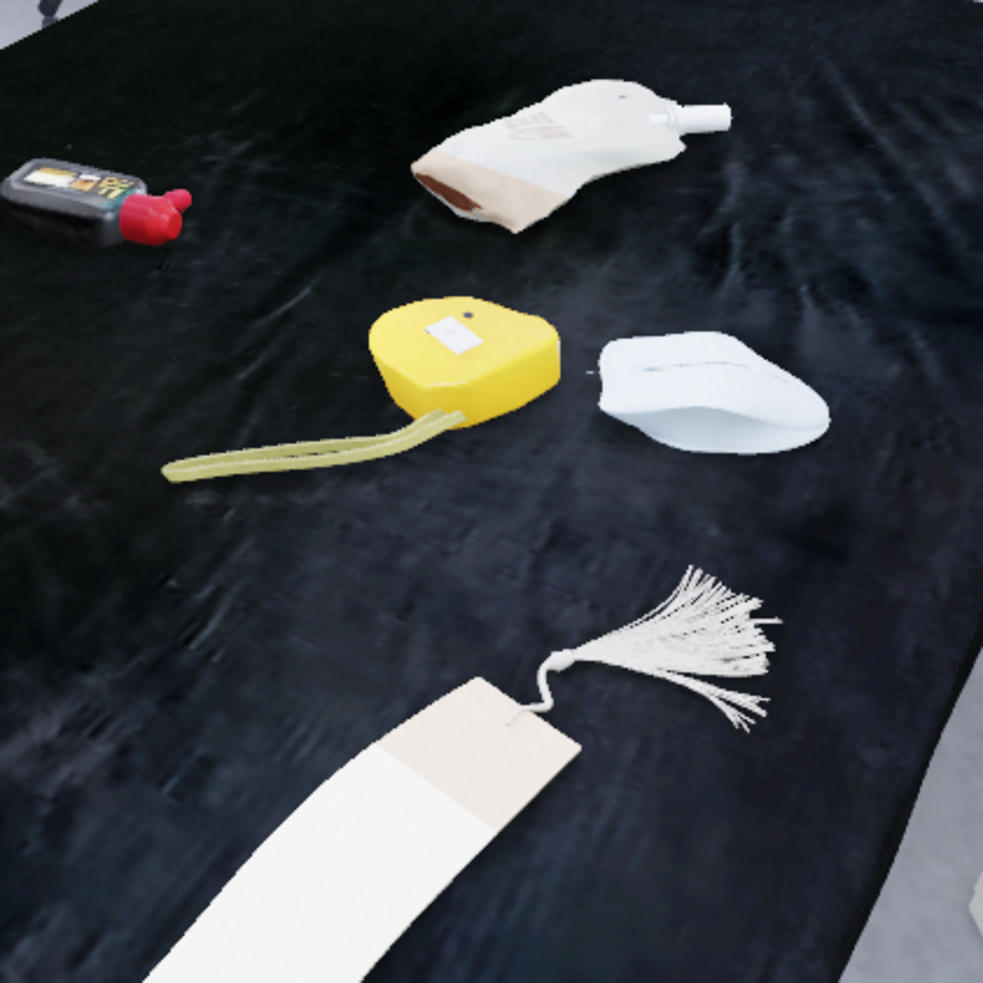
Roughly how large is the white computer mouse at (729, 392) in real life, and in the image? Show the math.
Actual size ≈ 10.1 cm
Edges: (602, 392), (812, 392)
Size in the image = 812 - 602 = 210 px
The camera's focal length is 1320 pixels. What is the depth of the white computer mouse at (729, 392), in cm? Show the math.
Depth = focal length · actual size / size in the image = 1320 · 10.1 / 210 = 63.5 cm
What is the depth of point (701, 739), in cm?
48.4
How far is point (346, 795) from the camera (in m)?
0.46
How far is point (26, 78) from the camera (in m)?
0.94
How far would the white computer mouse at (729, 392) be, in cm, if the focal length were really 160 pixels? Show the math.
Depth = focal length · actual size / size in the image = 160 · 10.1 / 210 = 7.7 cm
